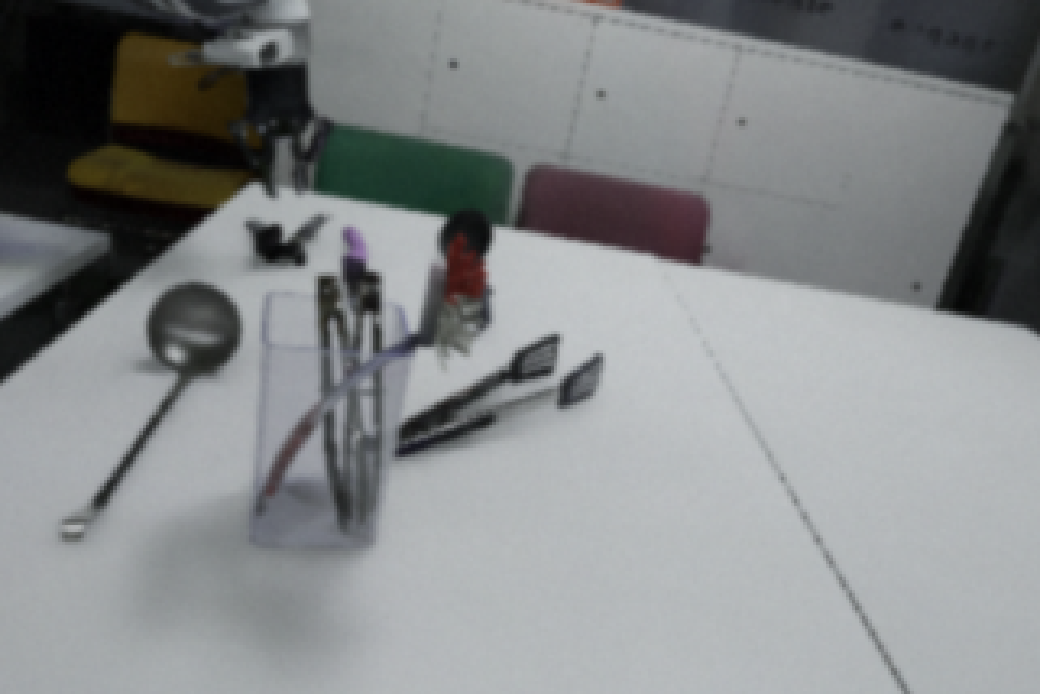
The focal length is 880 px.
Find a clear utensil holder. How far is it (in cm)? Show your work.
Location: (280, 488)
Opposite edges: (307, 295), (307, 593)
Size in pixels = 593 - 295 = 298 px
True size ≈ 22.1 cm
Depth = focal length * true size / size in pixels = 880 * 22.1 / 298 = 65.3 cm
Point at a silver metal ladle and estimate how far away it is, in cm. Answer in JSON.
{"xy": [183, 338], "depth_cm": 89.4}
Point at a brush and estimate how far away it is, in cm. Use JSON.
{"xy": [468, 290], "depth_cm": 59.0}
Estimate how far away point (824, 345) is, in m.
1.367
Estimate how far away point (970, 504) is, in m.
0.949
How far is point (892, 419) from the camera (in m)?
1.133
